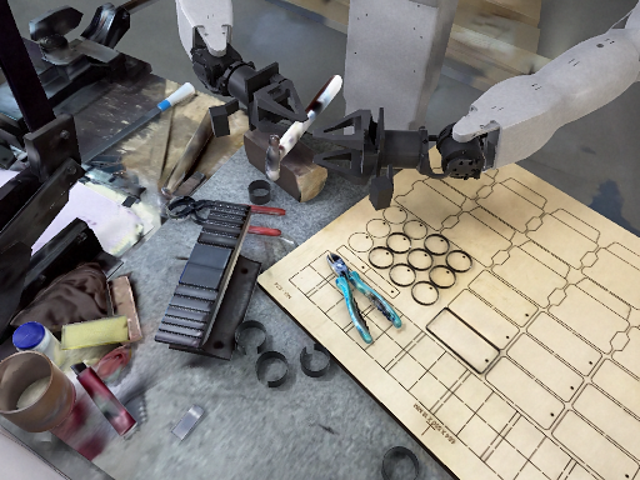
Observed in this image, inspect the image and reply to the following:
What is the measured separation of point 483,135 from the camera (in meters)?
0.737

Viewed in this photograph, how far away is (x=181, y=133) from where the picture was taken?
1.071 m

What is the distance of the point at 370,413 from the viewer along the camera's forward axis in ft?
2.275

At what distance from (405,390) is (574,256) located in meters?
0.392

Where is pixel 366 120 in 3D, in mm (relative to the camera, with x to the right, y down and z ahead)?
(67, -170, 707)

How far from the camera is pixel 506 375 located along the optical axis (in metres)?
0.713

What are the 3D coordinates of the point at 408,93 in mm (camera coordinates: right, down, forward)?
(191, -318, 1074)

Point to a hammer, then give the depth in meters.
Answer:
(331, 85), 0.813 meters

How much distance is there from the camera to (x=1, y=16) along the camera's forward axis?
1.957 ft

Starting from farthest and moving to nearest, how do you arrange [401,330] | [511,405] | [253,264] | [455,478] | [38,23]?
[38,23] → [253,264] → [401,330] → [511,405] → [455,478]

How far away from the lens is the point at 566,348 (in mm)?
741

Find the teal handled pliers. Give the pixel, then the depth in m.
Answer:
[368, 291], 0.774 m

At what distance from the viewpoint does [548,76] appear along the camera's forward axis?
0.745 metres

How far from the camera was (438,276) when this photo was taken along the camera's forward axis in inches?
32.01

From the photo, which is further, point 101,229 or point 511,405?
point 101,229

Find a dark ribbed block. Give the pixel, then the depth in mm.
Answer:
(198, 311), 658 mm

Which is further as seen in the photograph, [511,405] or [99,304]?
[99,304]

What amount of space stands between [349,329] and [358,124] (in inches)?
11.99

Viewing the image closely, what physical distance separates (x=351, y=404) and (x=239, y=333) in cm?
19.9

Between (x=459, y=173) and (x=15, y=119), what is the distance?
84.9 centimetres
